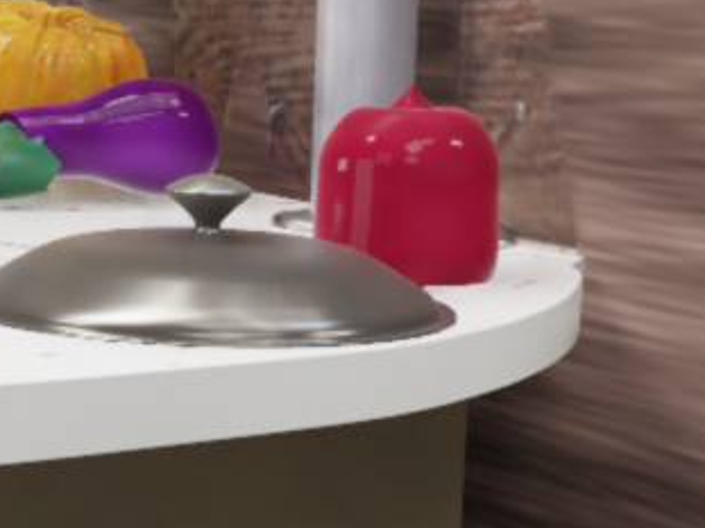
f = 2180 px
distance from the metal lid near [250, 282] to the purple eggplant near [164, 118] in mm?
228
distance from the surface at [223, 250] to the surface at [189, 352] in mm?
38
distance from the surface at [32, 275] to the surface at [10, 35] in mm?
249
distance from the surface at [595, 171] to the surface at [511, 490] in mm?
87
